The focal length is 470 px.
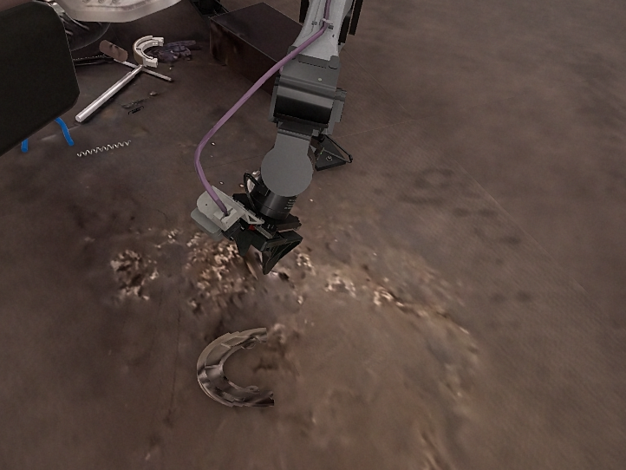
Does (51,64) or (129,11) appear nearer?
(129,11)

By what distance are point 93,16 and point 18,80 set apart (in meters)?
0.185

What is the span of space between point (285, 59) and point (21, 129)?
390 millimetres

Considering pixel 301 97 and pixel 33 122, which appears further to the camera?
pixel 33 122

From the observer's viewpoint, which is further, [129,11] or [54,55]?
[54,55]

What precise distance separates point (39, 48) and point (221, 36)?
63.7cm

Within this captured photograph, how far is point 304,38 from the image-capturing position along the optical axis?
1.912 ft

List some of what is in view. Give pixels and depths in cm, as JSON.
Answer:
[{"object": "off-white brake shoe", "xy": [139, 51], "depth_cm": 119.7}, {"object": "t-handle wrench", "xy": [86, 114], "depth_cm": 102.0}, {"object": "dark rag", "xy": [161, 52], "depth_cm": 122.6}]

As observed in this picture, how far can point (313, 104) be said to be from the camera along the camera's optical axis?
21.87 inches

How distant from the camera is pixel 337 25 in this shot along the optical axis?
23.83 inches

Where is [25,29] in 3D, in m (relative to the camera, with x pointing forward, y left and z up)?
(0.610, 0.368, 0.262)

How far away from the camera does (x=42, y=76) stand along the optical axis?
654mm

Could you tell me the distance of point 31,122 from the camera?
2.196 feet

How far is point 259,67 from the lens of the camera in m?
1.162

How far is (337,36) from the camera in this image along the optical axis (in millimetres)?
600

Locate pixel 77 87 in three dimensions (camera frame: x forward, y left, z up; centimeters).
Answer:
(72.8, 36.0, 22.6)

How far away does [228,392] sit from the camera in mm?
677

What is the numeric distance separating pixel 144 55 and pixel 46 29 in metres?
0.579
